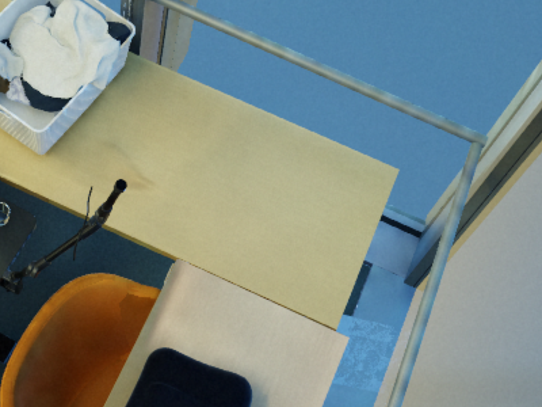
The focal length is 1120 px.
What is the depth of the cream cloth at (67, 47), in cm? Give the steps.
Real size: about 24.4 cm
Opposite edges: (27, 81), (102, 18)
Size in pixels = sqrt((102 - 27)^2 + (81 - 18)^2) = 98 px
Depth = focal length * real size / size in pixels = 1120 * 24.4 / 98 = 278.9 cm
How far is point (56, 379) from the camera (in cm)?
274.5
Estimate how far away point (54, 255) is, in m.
2.418
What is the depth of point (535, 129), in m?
2.536
